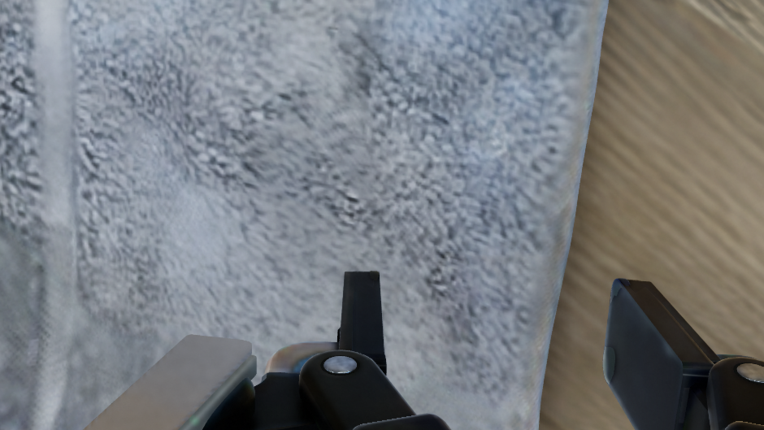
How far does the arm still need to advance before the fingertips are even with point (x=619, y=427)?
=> 4.5 cm in the pointing direction.
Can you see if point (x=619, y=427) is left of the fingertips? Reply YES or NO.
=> NO.
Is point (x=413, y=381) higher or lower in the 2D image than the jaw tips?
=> In the 2D image, point (x=413, y=381) appears lower than the jaw tips.
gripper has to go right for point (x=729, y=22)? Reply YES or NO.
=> YES.
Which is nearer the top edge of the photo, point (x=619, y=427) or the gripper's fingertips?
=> The gripper's fingertips are nearer the top of the photo than point (x=619, y=427).
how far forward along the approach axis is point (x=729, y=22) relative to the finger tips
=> Approx. 4.4 cm.
